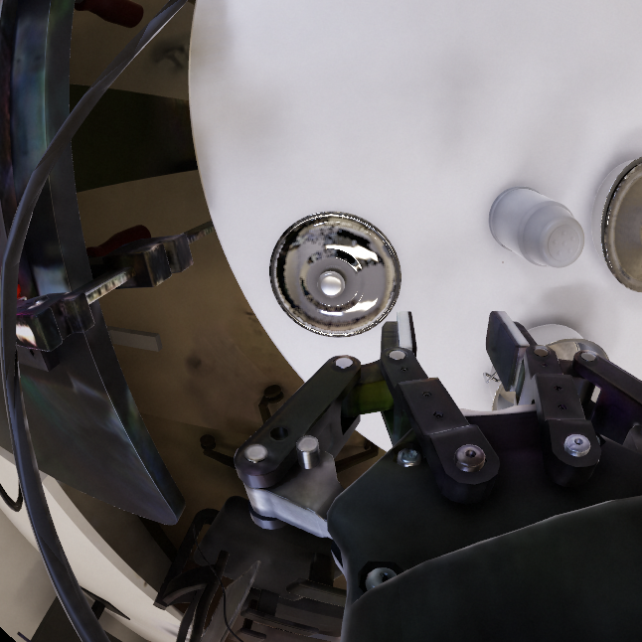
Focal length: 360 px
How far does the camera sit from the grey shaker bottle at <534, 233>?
approximately 15.7 cm
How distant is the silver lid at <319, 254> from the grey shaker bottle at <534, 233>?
approximately 13.7 cm
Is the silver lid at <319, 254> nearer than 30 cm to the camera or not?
yes
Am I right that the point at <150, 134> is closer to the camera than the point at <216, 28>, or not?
no
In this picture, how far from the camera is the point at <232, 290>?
approximately 111.6 cm
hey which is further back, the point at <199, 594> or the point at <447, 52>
the point at <199, 594>
